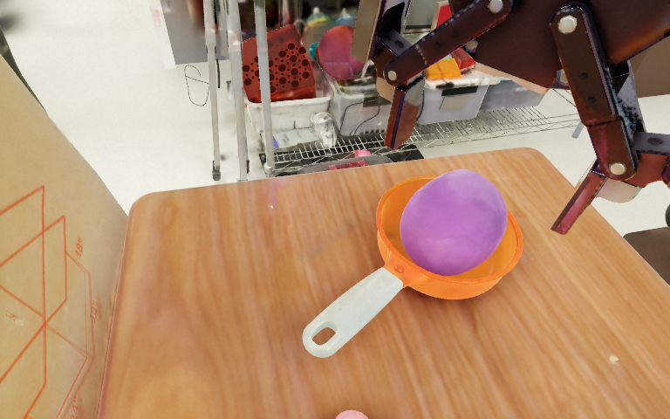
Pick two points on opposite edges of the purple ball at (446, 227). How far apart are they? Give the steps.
True size ~ 6.4 cm
Endpoints: (407, 254), (499, 192)
Size in the image = sqrt((499 - 407)**2 + (254 - 192)**2) = 111 px
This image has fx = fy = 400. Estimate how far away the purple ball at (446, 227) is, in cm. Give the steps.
Depth = focal length * true size / size in the image = 400 * 6.4 / 111 = 23.1 cm
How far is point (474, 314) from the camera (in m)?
0.24
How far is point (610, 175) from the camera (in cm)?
15.5
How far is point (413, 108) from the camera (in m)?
0.21
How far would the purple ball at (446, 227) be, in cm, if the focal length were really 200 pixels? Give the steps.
Depth = focal length * true size / size in the image = 200 * 6.4 / 111 = 11.5 cm
